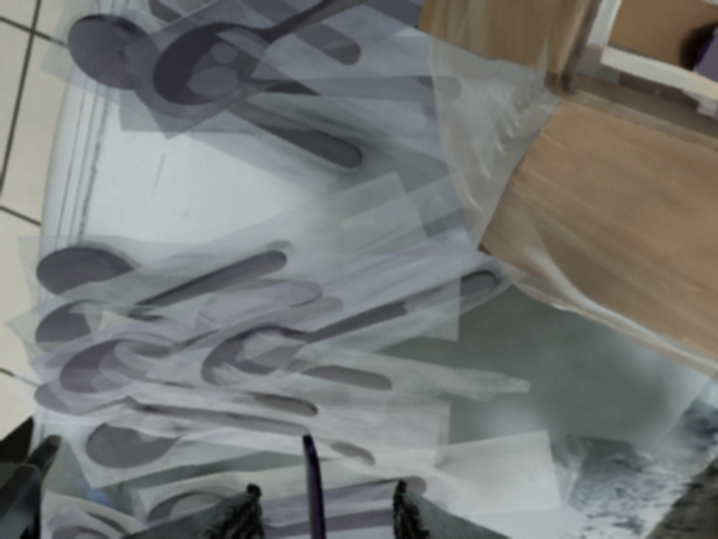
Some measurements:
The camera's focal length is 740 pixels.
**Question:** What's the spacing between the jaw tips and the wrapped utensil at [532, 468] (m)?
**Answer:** 0.205 m

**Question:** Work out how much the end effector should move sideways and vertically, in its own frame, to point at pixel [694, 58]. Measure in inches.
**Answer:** Right 5.8 in, then up 4.9 in

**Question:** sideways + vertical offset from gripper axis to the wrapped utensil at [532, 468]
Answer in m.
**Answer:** Right 0.096 m, then down 0.076 m

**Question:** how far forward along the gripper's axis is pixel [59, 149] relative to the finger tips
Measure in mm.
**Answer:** 230 mm

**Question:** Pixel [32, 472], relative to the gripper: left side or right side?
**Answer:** Left

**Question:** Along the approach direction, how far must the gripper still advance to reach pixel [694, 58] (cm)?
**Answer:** 13.9 cm

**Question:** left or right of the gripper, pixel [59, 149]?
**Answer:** Left

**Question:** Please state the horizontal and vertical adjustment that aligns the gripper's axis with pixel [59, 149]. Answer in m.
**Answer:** Left 0.156 m, then up 0.081 m

